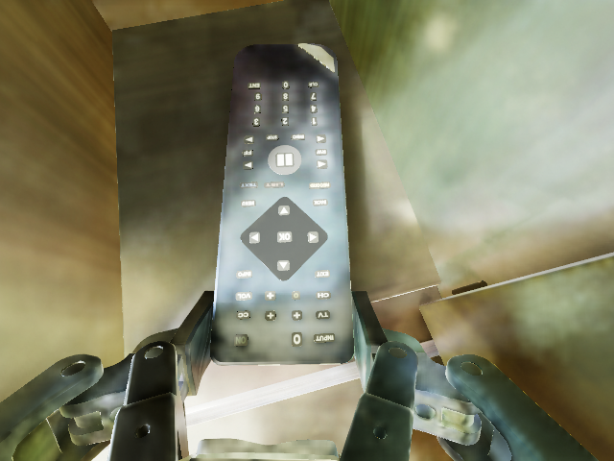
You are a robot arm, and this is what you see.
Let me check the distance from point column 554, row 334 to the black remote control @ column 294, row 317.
0.078 meters.
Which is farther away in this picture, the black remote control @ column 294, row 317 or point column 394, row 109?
Point column 394, row 109.
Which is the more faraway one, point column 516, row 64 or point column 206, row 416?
Point column 206, row 416.
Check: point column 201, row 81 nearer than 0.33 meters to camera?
Yes.
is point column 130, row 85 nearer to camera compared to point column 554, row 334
No.
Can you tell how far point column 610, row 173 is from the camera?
0.064 meters.
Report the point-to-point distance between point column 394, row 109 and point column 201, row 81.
0.130 meters.
